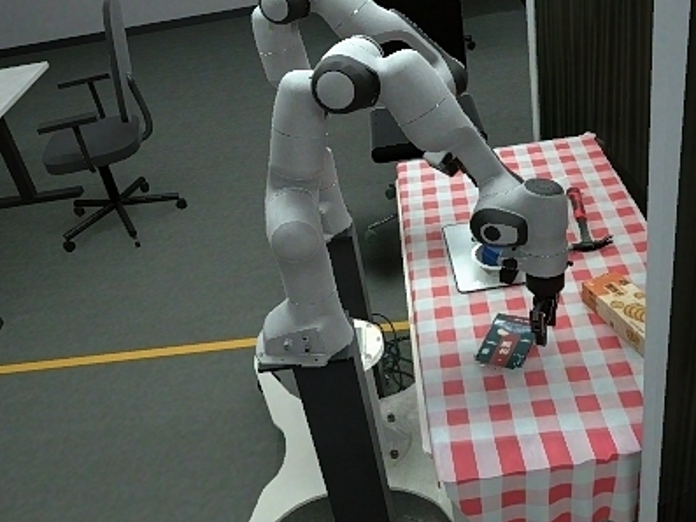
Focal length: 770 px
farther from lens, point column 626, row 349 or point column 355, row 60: point column 626, row 349
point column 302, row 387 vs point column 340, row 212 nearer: point column 302, row 387
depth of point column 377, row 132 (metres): 3.20
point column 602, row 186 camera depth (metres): 2.09
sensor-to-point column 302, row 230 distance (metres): 1.46
